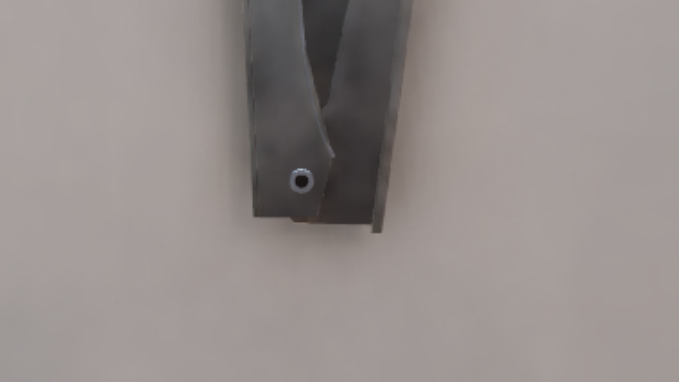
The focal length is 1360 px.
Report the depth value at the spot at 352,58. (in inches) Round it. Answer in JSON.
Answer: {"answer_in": 7}
